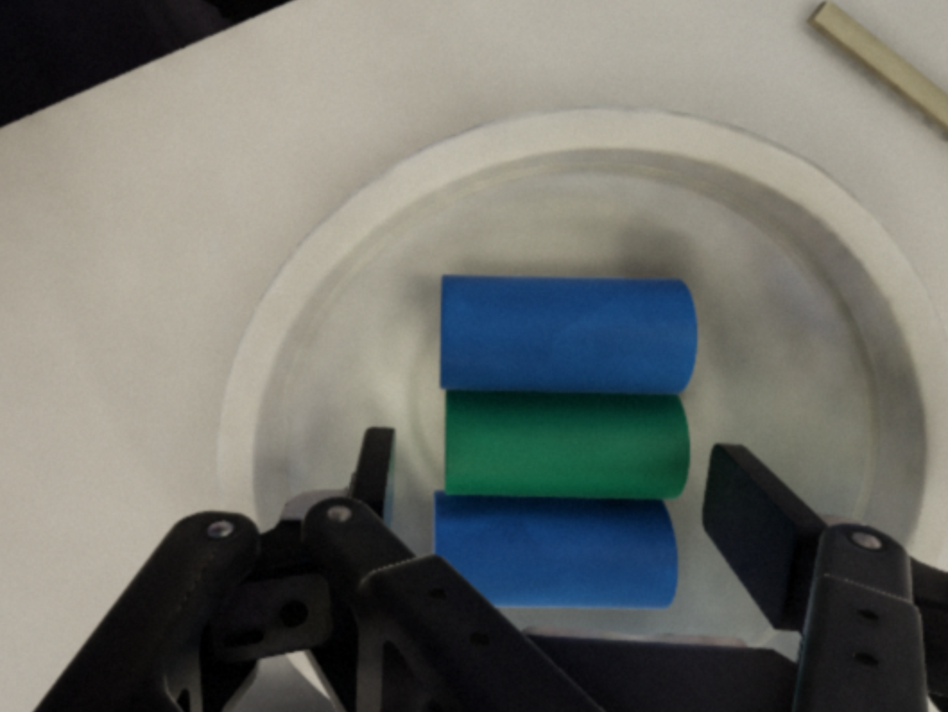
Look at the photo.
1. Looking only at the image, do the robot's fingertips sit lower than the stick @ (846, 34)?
Yes.
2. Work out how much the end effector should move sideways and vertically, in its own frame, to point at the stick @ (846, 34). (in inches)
3.0 in right and 3.9 in up.
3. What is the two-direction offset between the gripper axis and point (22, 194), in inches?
5.7 in left and 2.3 in up.
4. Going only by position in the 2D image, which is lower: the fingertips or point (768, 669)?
Point (768, 669).
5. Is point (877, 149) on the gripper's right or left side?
Right.
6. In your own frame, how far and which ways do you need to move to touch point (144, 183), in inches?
4.3 in left, 2.5 in up and 1.5 in forward.
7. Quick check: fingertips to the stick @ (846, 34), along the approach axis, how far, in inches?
Approx. 1.3 in.
